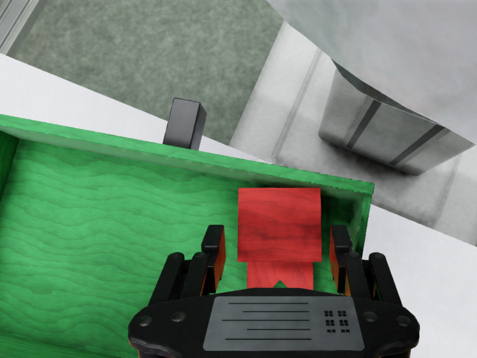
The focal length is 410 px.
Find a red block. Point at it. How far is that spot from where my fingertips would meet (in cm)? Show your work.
Where the fingertips would meet: pixel (277, 243), depth ≈ 19.6 cm
Red block: pixel (264, 213), depth ≈ 21.8 cm
Forward = object depth − fingertip depth = 21.8 − 19.6 = 2.2 cm
Right of the fingertips ≈ -0.8 cm
Down from the fingertips ≈ -1.3 cm
Distance = √(forward² + right² + down²) = √(2.2² + (-0.8)² + (-1.3)²) = 2.7 cm
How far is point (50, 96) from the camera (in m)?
0.44
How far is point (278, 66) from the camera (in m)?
0.78
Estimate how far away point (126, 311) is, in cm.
23.8
